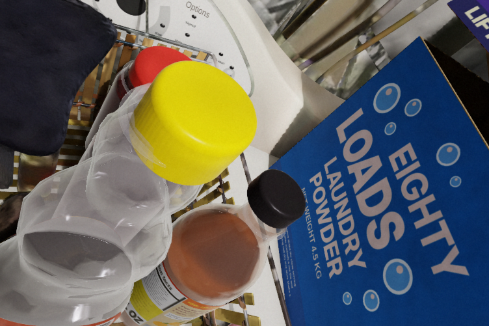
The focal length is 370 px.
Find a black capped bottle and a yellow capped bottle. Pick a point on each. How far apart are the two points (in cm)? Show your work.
Black capped bottle: at (209, 267), depth ~ 20.9 cm
Yellow capped bottle: at (110, 243), depth ~ 13.5 cm
Offset in the image plane ~ 5.1 cm
Depth offset = 20.9 - 13.5 = 7.4 cm
Total distance = sqrt(offset in the image plane**2 + depth offset**2) = sqrt(5.1**2 + 7.4**2) = 9.0 cm
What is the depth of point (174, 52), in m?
0.320
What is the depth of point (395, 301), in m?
0.279
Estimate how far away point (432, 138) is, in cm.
29.3
